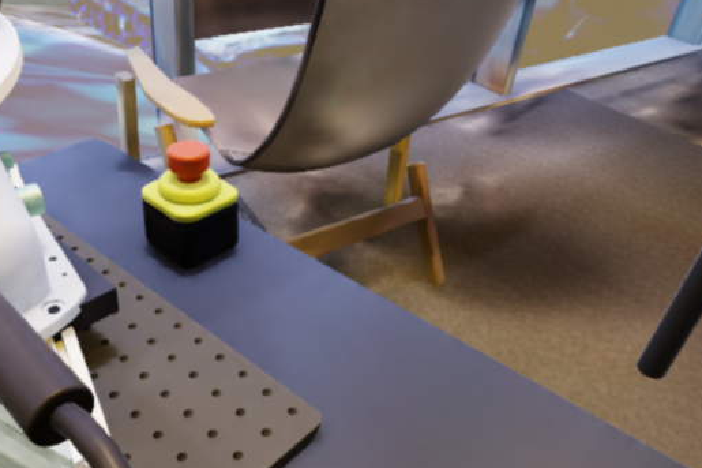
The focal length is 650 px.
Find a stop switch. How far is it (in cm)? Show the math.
Position in the image: (199, 220)
Edges: (167, 169), (213, 256)
Apparent span = sqrt((213 - 167)^2 + (256 - 169)^2) = 98 px
Real span ≈ 9.1 cm
Distance = focal length * real span / apparent span = 650 * 9.1 / 98 = 60.4 cm
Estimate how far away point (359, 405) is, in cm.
47.3
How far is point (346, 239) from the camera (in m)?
1.56
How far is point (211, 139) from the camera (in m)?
1.50
